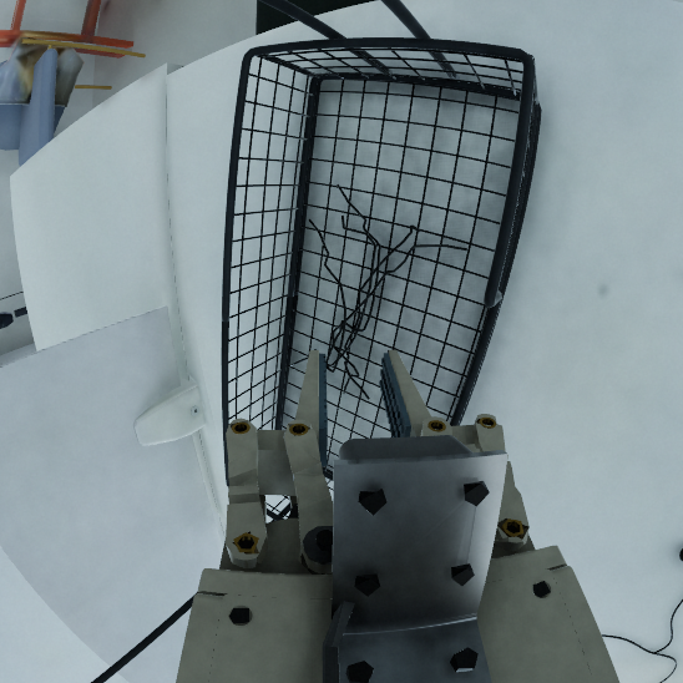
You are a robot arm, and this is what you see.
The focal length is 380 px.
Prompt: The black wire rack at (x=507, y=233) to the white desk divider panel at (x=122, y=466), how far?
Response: 30.6 centimetres

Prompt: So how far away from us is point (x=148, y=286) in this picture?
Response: 30.4 centimetres

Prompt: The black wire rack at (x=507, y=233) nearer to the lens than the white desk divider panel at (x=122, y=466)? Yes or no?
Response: Yes

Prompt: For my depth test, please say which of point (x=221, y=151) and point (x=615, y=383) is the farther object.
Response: Point (x=221, y=151)

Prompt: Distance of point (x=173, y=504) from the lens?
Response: 31.3 centimetres

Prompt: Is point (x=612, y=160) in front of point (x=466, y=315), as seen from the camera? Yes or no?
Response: Yes

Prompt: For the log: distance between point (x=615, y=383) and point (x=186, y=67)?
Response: 33.2 centimetres

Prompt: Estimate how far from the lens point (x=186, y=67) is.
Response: 20.8 centimetres

